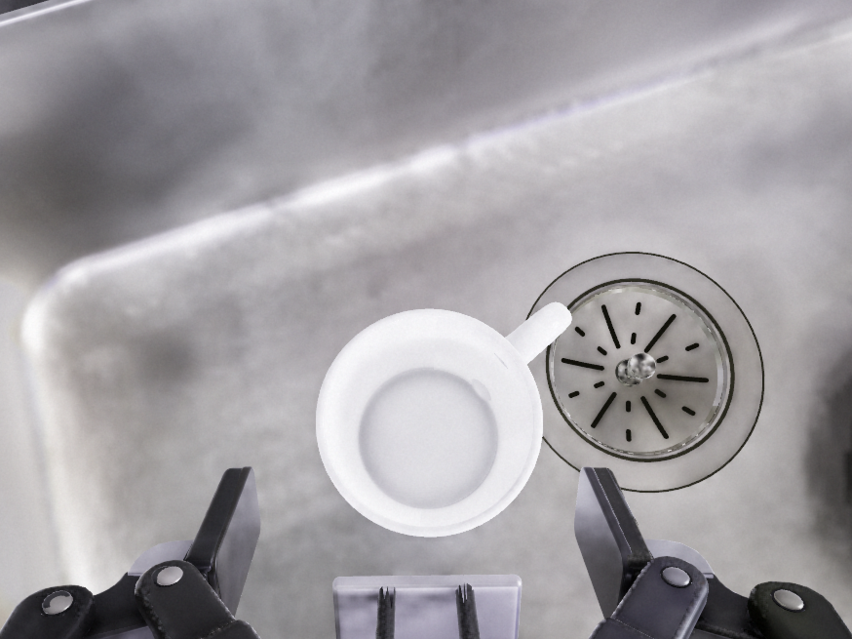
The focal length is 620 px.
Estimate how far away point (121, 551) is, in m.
0.262
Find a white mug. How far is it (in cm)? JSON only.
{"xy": [406, 419], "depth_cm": 27.0}
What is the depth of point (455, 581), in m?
0.098
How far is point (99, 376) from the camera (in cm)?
28.1
